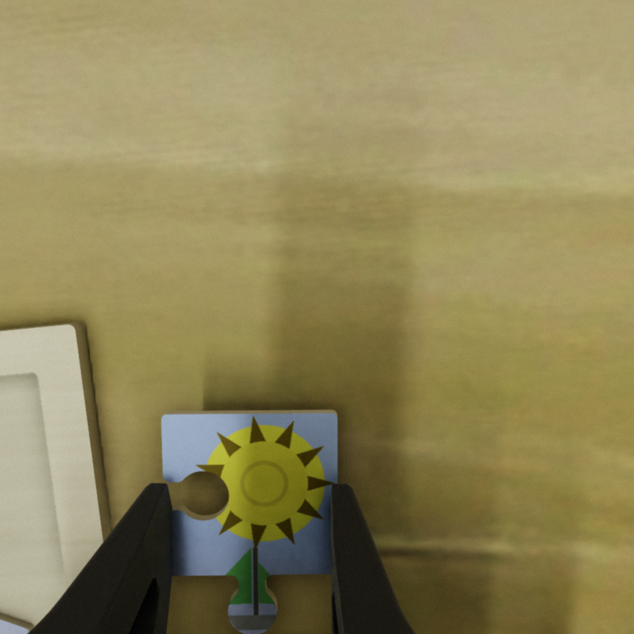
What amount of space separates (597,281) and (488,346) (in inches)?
1.00

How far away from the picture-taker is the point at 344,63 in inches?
5.78

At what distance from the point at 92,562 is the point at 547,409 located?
0.094m

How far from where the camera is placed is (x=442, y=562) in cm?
15.5

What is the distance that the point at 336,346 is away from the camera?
0.500 ft

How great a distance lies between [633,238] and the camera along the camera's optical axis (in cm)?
14.6

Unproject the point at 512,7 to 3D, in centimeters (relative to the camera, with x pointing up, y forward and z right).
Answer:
(6.1, 14.4, 3.9)

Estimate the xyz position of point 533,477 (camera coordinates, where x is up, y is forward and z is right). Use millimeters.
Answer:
(-34, 152, 45)

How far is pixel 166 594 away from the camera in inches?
4.84

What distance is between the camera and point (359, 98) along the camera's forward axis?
0.483 ft

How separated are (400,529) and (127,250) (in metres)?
0.083

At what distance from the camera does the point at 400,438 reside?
0.503 feet

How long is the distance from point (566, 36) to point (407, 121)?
3.5 centimetres

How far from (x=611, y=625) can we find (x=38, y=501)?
0.410ft

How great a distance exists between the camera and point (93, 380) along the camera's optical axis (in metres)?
0.156

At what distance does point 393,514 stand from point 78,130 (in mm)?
104

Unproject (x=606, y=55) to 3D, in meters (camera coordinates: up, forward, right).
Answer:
(0.052, 0.143, 0.057)

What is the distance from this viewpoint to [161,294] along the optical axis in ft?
0.504
